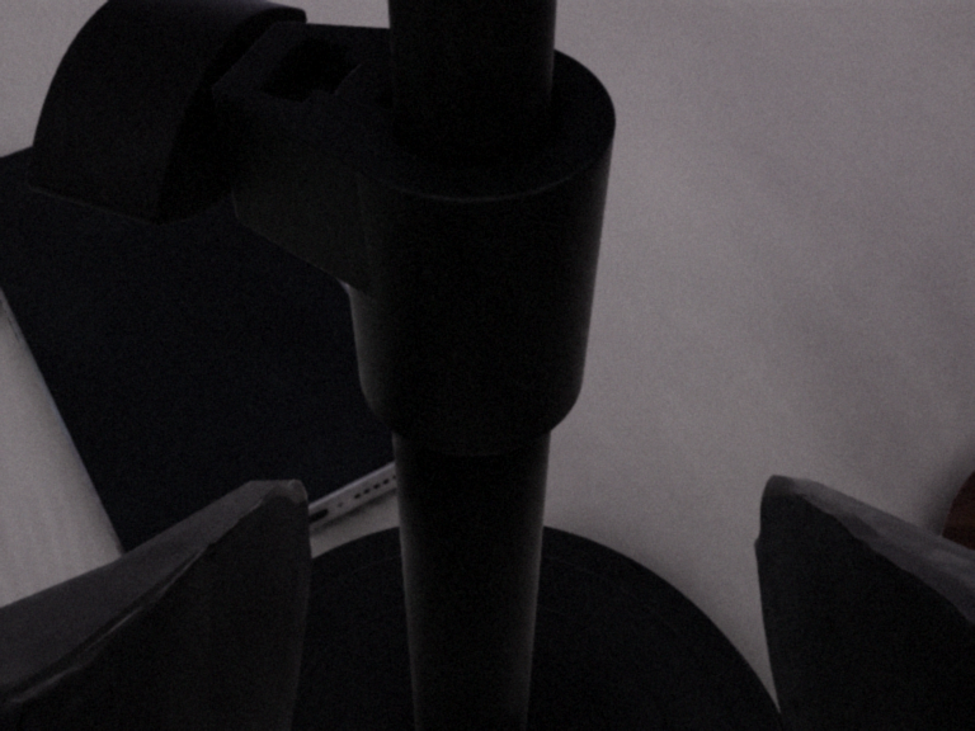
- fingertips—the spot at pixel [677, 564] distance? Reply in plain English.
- I'd put it at 12cm.
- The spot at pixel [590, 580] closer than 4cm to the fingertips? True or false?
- False
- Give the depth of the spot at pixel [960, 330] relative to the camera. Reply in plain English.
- I'd say 28cm.
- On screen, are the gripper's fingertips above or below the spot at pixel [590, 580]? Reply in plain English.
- In the image, the gripper's fingertips are above the spot at pixel [590, 580].
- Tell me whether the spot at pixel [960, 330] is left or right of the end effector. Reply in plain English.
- My answer: right.
